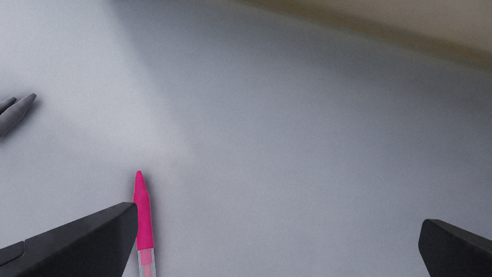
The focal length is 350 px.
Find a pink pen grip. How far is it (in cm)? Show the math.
Pixel: (141, 242)
Endpoints: (138, 170), (145, 248)
Apparent size = √((145 - 138)² + (248 - 170)²) = 78 px
Real size ≈ 5.8 cm
Distance = focal length × real size / apparent size = 350 × 5.8 / 78 = 26.0 cm
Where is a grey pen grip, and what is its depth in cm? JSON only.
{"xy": [8, 122], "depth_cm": 27.2}
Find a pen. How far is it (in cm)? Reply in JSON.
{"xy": [145, 271], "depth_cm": 23.4}
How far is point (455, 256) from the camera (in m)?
0.09
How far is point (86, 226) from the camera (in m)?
0.08
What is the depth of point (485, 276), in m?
0.08
